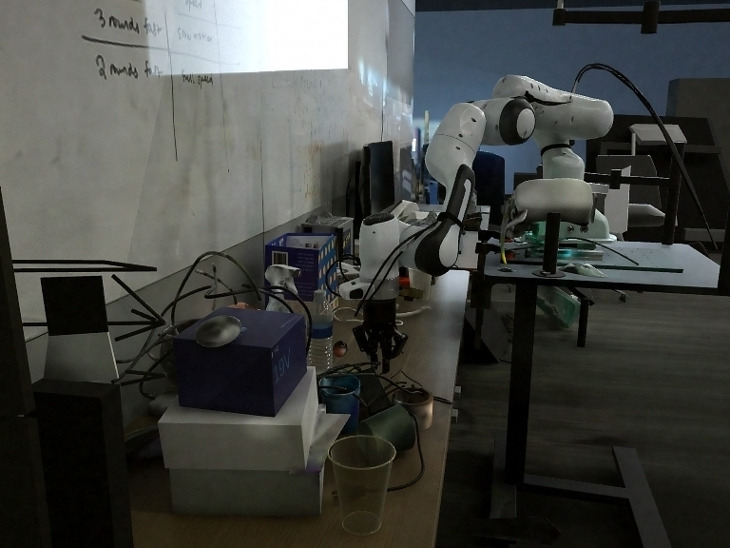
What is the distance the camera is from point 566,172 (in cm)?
176.4

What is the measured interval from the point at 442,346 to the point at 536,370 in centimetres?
161.3

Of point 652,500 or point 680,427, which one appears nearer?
point 652,500

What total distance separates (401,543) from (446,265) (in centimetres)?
63.0

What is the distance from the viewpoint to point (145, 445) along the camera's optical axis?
110.7cm

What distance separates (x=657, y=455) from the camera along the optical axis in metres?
2.339

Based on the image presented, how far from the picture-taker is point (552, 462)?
2283mm

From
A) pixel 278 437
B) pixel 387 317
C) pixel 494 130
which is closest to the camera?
pixel 278 437

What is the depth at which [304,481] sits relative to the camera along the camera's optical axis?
3.074 feet

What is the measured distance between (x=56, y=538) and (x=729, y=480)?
2.149 metres

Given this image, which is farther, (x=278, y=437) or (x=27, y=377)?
(x=278, y=437)

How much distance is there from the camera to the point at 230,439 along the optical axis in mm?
919

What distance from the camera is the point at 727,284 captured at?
1.382 metres

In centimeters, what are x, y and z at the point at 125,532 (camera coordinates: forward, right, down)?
(81.7, -30.4, 32.8)

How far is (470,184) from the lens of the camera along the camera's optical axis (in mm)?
1428

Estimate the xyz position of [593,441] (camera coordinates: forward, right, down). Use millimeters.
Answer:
(2435, 866, 636)

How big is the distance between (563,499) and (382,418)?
1.234 meters

